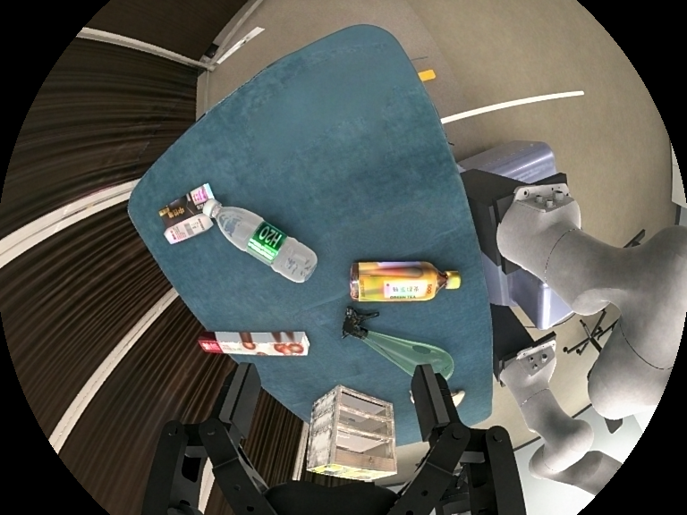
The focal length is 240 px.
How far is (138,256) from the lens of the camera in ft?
2.259

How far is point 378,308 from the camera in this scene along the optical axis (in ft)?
1.641

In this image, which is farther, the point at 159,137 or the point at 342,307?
the point at 159,137

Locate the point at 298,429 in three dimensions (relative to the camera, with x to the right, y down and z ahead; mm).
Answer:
(-266, 1013, 1140)

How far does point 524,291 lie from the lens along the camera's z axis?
21.26 inches

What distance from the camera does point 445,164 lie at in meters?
0.366

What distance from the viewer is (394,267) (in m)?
0.415

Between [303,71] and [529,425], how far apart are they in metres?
0.961

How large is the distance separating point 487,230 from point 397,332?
30.5 centimetres

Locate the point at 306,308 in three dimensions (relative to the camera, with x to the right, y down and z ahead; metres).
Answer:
(-0.081, 0.110, 0.509)

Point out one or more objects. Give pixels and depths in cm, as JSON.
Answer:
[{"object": "clear water bottle", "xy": [257, 233], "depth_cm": 37.5}, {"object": "yellow tea bottle", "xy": [394, 283], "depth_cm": 40.0}, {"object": "white drawer organizer", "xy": [351, 446], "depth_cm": 49.7}, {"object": "green spray bottle", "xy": [398, 349], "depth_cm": 48.6}]

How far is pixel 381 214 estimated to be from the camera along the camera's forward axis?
411mm

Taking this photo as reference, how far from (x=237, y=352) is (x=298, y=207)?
0.404 metres

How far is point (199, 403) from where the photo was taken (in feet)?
2.572

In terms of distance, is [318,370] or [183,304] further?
[183,304]

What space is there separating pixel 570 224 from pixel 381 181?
33.1cm

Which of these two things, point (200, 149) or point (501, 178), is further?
point (501, 178)

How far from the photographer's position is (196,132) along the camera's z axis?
0.353 metres
